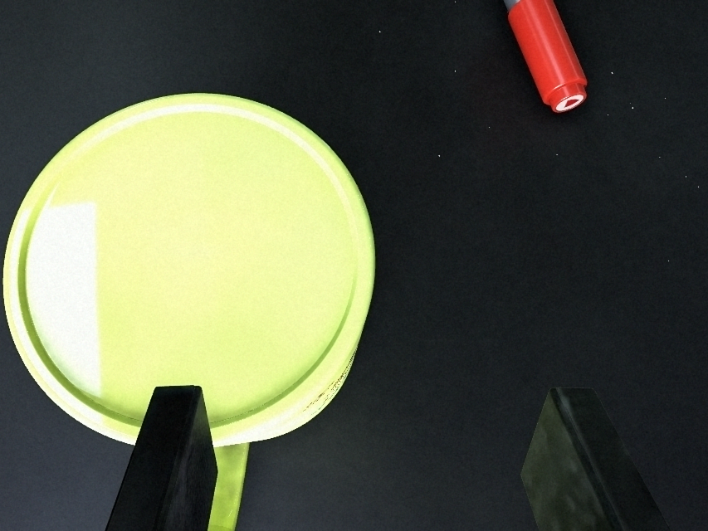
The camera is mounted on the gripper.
Prompt: depth from camera for the yellow green mug at 144,208
A) 3.4 inches
B) 2.3 inches
C) 5.1 inches
Response: C)

Prompt: How far is the surface at 326,432 from me, looking through this camera?
A) 4.4 inches
B) 15.2 inches
C) 28.0 inches
D) 8.2 inches
Response: D)

Prompt: Estimate the distance from the camera to the surface at 578,367.
A) 4.7 inches
B) 8.6 inches
Response: B)

